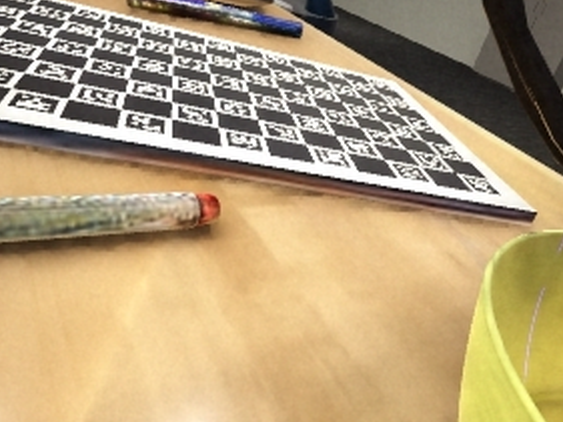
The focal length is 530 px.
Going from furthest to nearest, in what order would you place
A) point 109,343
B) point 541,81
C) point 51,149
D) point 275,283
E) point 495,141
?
point 495,141 → point 51,149 → point 275,283 → point 109,343 → point 541,81

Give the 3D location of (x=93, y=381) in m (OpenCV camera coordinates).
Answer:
(-0.040, 0.036, 0.115)

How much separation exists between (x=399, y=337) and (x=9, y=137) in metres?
0.147

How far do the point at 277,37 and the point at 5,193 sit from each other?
0.367 metres

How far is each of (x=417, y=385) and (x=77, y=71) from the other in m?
0.200

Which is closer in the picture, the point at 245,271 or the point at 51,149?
the point at 245,271

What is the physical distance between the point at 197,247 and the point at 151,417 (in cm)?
6.5

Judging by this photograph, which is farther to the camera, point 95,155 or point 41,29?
point 41,29

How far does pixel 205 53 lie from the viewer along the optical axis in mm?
334

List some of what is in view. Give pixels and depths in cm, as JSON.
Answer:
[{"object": "red-capped marker", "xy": [53, 219], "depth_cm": 14.4}]

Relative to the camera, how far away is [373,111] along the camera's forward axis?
12.76 inches

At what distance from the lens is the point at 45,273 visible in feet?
0.460

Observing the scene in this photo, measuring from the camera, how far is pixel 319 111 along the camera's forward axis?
294 mm

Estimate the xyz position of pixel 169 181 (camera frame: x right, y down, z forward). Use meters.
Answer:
(-0.041, -0.011, 0.199)

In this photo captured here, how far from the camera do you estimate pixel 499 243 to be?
228 mm

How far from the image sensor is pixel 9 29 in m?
0.272

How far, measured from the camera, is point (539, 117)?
0.314 ft

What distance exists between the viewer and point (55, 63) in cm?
24.8
